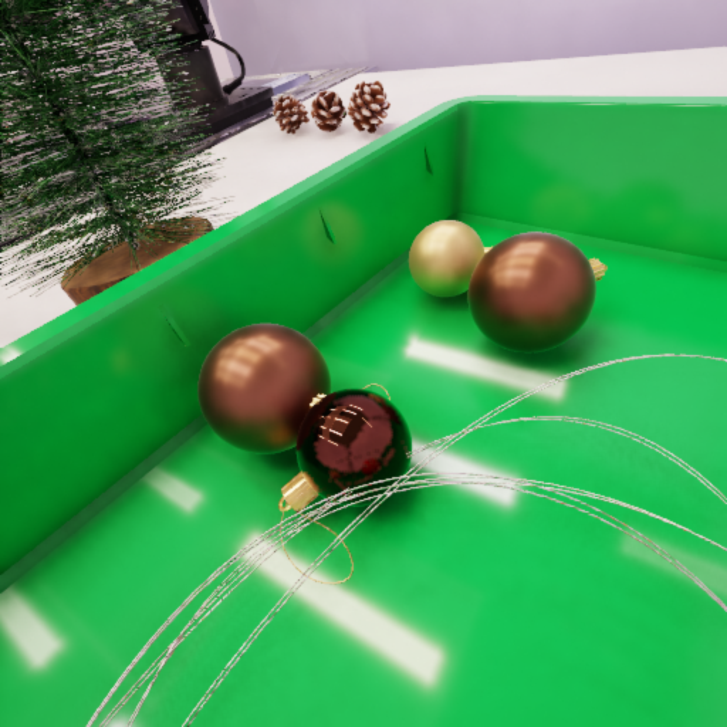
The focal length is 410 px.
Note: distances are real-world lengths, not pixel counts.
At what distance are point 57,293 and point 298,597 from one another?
0.870 feet

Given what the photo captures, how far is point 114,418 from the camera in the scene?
126 mm

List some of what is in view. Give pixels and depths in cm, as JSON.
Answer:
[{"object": "brown pine cone ornament", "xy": [365, 110], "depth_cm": 38.0}, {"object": "gold ball ornament", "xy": [442, 244], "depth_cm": 15.8}, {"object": "matte dark brown ball ornament", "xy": [252, 365], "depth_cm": 11.0}, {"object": "glossy dark brown ball ornament", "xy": [331, 433], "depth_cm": 10.0}]

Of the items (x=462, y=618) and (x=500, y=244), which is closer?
(x=462, y=618)

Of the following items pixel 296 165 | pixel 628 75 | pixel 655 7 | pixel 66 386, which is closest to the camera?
pixel 66 386

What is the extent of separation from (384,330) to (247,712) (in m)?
0.125

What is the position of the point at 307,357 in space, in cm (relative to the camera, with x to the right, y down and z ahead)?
(-1.6, -0.2, 11.8)

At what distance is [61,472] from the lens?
12.0 cm

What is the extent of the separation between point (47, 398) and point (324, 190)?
0.369ft

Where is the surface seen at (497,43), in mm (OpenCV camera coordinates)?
(186, -445, 576)

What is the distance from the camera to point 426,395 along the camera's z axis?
14.2 cm

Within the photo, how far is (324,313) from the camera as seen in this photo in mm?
179

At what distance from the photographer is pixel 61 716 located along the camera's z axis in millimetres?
93

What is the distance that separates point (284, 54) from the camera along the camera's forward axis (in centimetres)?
76.2

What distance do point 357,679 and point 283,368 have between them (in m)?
0.073

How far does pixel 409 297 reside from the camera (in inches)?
7.23

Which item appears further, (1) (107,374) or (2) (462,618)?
(1) (107,374)

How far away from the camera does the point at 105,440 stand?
0.416ft
